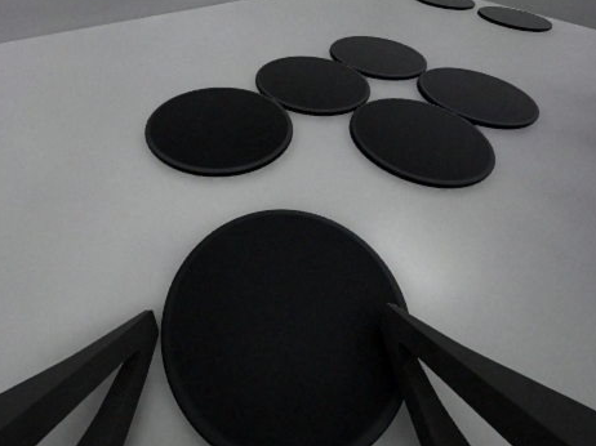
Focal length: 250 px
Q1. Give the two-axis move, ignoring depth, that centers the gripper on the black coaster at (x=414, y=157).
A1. right: 10.7 centimetres, up: 4.8 centimetres

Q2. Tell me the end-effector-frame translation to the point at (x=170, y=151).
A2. left: 6.8 centimetres, up: 5.4 centimetres, forward: 9.7 centimetres

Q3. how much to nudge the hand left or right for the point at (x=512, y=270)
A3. right: 13.4 centimetres

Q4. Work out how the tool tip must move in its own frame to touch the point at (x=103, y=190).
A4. left: 10.2 centimetres, up: 3.5 centimetres, forward: 7.0 centimetres

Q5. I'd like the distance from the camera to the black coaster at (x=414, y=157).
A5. roughly 18.3 centimetres

